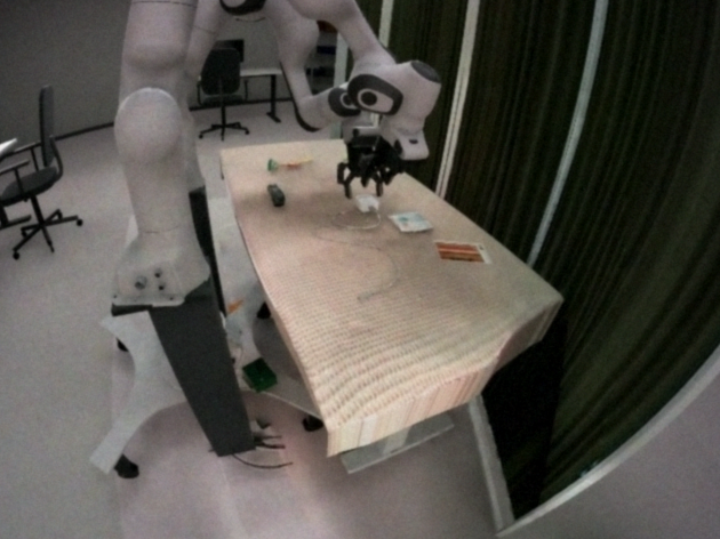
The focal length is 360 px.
Range to the beige tablecloth @ [408, 377]? 57.5 centimeters.
I'd like to know which is nearer the camera: the striped card @ [468, 252] or point [440, 211]. The striped card @ [468, 252].
Can you tell me which is farther away, point [440, 117] or point [704, 326]? Point [440, 117].
Could you check if point [626, 389] is closer to the camera than 80 centimeters? (yes/no) Yes.
Pick the farther one: point [685, 230] or point [380, 264]. Point [380, 264].
How far back from the lens is point [480, 242]? 91.2 centimeters.
